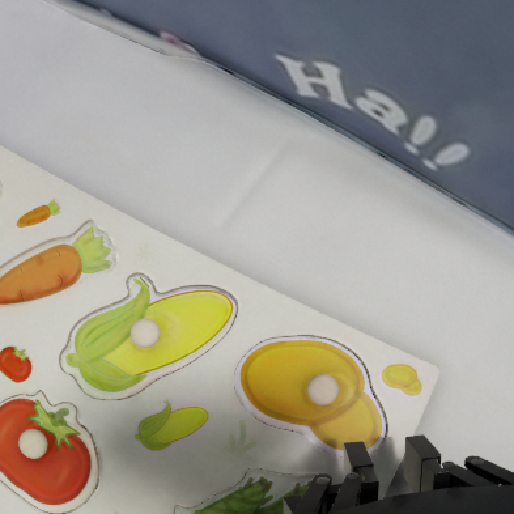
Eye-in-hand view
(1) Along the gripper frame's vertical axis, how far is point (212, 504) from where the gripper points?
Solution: Down by 27mm.
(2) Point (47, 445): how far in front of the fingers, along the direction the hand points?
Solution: About 21mm.
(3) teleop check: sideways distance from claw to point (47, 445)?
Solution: Left by 141mm.
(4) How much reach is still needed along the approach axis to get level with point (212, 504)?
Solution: About 15mm.
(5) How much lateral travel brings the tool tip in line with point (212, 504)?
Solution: Left by 67mm.
